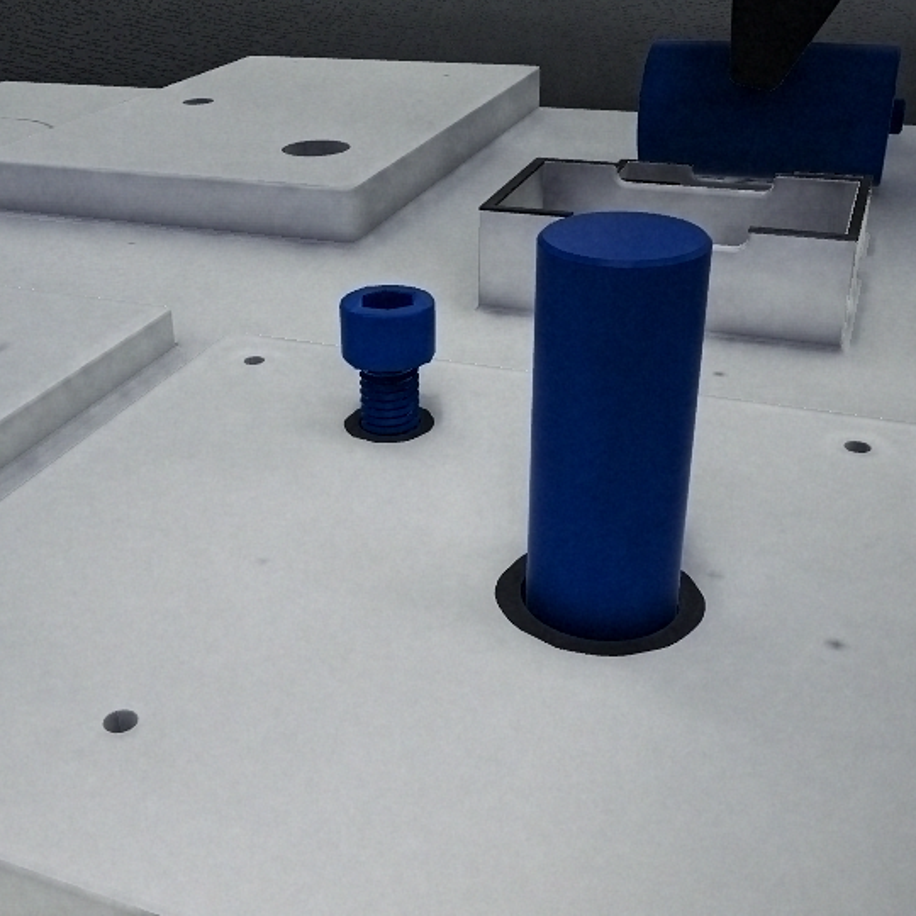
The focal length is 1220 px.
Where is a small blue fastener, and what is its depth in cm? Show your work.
Location: (382, 335)
Edge pixels: (387, 284), (387, 435)
Apparent span = 435 - 284 = 151 px
Real span ~ 2.1 cm
Depth = focal length * real span / apparent span = 1220 * 2.1 / 151 = 17.0 cm
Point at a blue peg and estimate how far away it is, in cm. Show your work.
Location: (597, 406)
Edge pixels: (611, 640), (625, 212)
Apparent span = sqrt((625 - 611)**2 + (640 - 212)**2) = 428 px
Real span ~ 4.3 cm
Depth = focal length * real span / apparent span = 1220 * 4.3 / 428 = 12.3 cm
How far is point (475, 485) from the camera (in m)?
0.15
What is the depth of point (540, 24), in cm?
59.1
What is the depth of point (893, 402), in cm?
19.2
